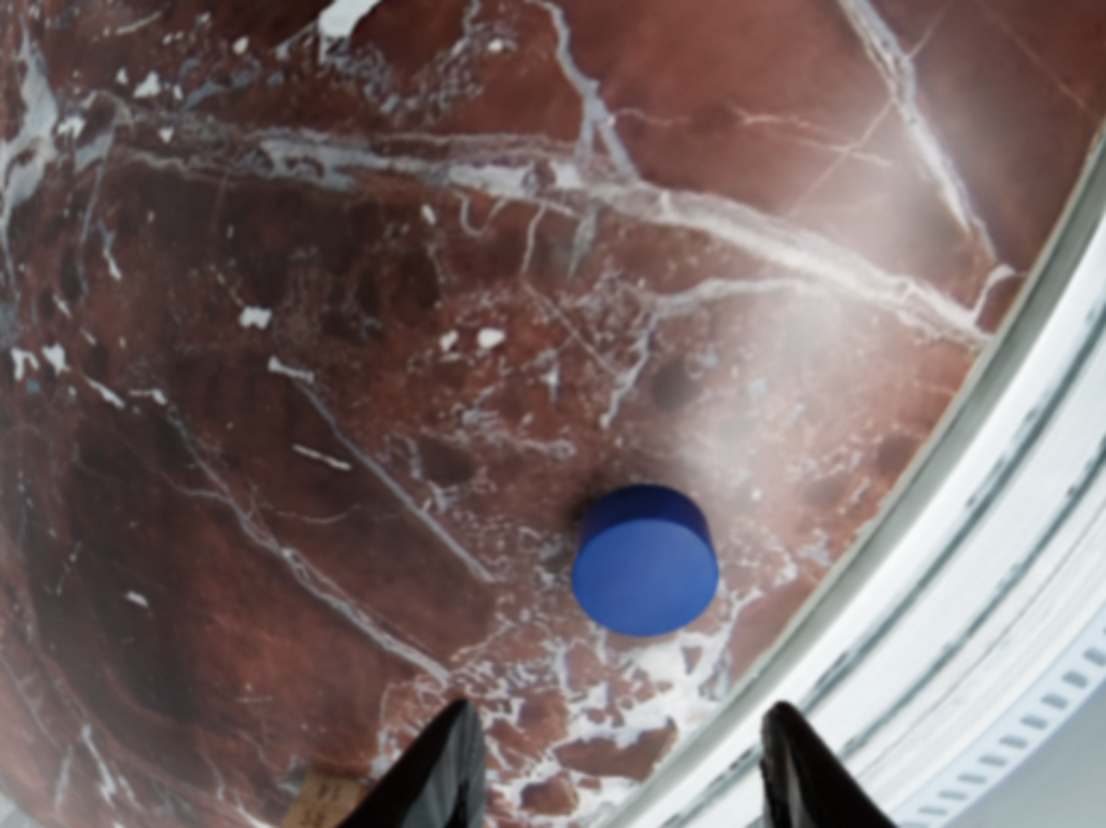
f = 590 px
The blue round block at (631, 568) — how wide is it in reality in centimetres? Format: JSON
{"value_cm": 2.8}
What distance is the blue round block at (631, 568) from the camera at in centimetres? Format: JSON
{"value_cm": 11.6}
